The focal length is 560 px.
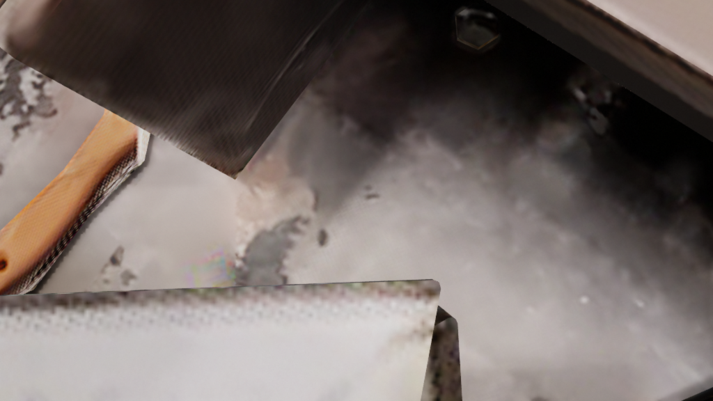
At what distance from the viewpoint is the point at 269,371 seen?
0.254ft

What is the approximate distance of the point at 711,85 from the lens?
0.089m

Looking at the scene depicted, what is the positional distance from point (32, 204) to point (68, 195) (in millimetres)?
18

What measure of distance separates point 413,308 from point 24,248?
0.818 ft

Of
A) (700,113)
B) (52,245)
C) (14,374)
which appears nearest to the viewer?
(14,374)

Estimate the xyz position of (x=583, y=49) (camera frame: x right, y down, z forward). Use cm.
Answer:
(4.2, -2.8, 10.3)

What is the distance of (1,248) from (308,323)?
248 mm

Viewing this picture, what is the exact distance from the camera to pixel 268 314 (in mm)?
78

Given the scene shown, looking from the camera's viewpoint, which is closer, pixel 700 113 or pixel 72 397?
pixel 72 397

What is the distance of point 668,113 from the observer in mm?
103

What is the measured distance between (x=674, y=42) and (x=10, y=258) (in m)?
0.282

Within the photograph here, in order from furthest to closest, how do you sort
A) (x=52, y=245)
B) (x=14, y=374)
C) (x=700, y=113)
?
(x=52, y=245), (x=700, y=113), (x=14, y=374)

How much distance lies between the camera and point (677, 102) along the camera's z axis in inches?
3.88

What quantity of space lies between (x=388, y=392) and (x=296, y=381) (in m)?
0.013

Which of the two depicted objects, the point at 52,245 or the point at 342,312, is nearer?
the point at 342,312

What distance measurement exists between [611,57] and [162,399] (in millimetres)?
92

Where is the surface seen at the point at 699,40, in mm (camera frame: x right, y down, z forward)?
(53, -25, 87)

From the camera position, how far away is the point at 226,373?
0.077 metres

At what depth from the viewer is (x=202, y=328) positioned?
0.077 m

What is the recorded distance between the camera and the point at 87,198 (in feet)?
0.871

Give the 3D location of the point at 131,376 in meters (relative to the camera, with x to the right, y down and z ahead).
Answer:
(-0.031, 0.024, 0.077)

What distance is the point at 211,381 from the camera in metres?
0.077
